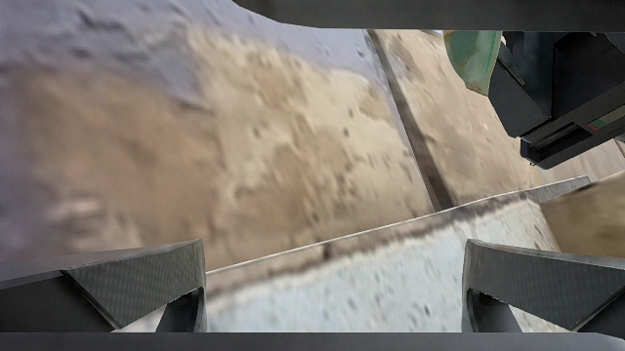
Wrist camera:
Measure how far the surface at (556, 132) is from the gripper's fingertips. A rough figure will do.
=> 17 cm.
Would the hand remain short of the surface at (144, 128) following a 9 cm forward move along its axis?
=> Yes.
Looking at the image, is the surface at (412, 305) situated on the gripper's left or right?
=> Right.
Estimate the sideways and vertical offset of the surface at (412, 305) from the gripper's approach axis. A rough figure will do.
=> 6 cm right and 13 cm down.
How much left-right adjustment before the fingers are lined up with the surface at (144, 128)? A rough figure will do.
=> 9 cm left.
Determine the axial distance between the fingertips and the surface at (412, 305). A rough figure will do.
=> 20 cm.
